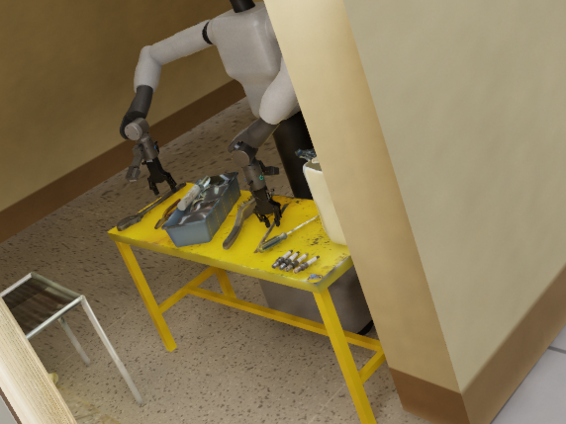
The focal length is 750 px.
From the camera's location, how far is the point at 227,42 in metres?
2.477

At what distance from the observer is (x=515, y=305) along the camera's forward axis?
7.261ft

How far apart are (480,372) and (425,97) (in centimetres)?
82.0

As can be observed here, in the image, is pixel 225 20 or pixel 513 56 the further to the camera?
pixel 225 20

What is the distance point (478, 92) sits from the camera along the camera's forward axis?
197.4 centimetres

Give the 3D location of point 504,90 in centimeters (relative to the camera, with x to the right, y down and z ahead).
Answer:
(62.3, -34.2, 205.6)

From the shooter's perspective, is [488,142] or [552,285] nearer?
[488,142]

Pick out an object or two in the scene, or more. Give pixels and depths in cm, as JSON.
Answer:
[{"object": "metal frame chair", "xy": [40, 301], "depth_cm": 277.7}]

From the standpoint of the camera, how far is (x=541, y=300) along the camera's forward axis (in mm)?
2318

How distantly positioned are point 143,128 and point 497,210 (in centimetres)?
127.8

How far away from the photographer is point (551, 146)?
226.5cm

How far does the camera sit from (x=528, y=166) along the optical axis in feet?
7.173

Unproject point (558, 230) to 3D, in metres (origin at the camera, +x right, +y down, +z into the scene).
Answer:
(0.880, 0.062, 2.347)

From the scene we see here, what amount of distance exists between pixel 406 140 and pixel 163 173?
3.967 ft

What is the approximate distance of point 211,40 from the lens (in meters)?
2.602

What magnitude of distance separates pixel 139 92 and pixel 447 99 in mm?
1270

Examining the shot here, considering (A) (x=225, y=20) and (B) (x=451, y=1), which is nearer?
(B) (x=451, y=1)

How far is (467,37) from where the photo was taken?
6.281ft
